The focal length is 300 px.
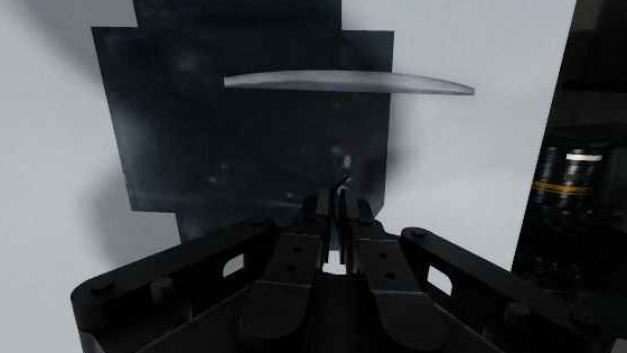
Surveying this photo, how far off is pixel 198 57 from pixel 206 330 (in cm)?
14.5

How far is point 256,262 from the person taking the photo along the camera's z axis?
0.107 meters

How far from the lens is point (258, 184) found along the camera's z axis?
18.4cm

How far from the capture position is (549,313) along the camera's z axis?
70 mm

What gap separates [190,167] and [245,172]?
0.034m

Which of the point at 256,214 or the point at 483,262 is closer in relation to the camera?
the point at 483,262

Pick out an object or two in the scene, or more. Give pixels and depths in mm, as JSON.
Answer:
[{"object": "light grey strip", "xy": [406, 85], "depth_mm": 156}]

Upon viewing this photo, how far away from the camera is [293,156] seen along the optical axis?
0.577ft

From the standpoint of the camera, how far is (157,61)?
0.551 feet

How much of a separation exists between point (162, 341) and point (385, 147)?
13.7 centimetres

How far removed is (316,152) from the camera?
174 millimetres

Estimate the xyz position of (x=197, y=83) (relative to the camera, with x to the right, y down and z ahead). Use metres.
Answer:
(-0.063, -0.051, 0.169)

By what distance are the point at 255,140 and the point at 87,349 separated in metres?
0.121

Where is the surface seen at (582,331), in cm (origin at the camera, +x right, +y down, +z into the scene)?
(6.0, 3.4, 6.5)

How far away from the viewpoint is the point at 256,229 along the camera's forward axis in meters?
0.105

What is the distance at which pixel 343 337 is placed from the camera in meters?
0.063

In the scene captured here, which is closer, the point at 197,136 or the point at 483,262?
the point at 483,262

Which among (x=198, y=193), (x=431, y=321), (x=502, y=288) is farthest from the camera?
(x=198, y=193)
